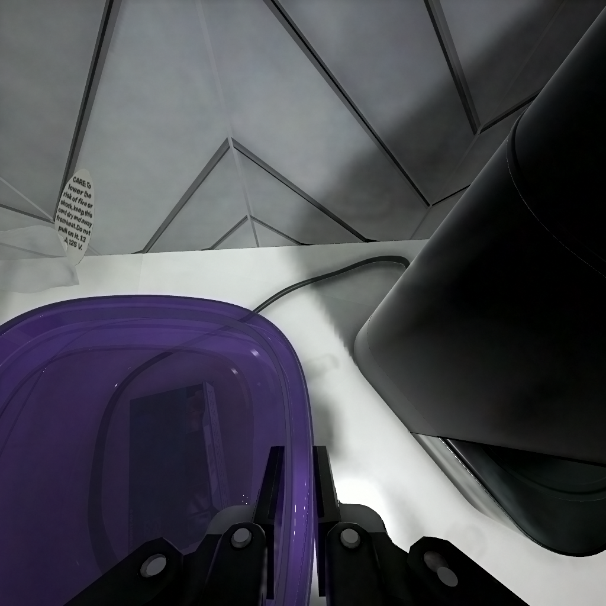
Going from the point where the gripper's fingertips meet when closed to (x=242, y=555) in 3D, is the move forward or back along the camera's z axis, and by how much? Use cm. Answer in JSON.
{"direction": "back", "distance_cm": 4.9}

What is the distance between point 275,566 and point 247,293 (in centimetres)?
18.2

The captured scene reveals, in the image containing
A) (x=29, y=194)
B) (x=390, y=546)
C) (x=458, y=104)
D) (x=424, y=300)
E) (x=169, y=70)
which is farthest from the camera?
(x=29, y=194)

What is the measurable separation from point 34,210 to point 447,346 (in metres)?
0.280

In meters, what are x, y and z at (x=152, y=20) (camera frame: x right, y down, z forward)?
(-0.061, -0.114, 0.104)

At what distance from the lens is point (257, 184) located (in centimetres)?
18.2

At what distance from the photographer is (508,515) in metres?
0.135

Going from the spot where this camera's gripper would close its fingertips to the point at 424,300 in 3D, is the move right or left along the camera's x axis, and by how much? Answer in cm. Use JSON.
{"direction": "right", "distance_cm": 4.6}

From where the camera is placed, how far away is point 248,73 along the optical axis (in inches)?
4.81

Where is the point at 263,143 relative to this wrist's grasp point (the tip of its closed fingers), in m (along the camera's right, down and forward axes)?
(-0.022, -0.165, 0.047)

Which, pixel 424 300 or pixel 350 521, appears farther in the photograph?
pixel 424 300

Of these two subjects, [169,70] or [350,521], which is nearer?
[350,521]

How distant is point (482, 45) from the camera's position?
0.119m

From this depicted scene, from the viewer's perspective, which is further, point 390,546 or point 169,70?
point 169,70

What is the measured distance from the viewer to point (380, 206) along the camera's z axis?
0.690ft

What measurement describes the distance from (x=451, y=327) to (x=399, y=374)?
66mm

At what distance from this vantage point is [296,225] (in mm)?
225

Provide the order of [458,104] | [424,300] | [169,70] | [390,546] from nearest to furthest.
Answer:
[390,546], [424,300], [169,70], [458,104]

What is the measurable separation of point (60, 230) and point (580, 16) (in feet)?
0.949

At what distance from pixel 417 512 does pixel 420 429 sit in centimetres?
5.6

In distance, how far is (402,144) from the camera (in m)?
0.161

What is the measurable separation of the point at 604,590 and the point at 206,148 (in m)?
0.360

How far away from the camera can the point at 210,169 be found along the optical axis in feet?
0.549

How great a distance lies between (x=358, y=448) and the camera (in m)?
0.185

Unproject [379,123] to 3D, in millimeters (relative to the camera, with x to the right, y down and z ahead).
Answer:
(44, -103, 148)

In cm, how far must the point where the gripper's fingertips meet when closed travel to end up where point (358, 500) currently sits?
9.9

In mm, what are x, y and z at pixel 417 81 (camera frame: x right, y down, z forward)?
(58, -111, 130)
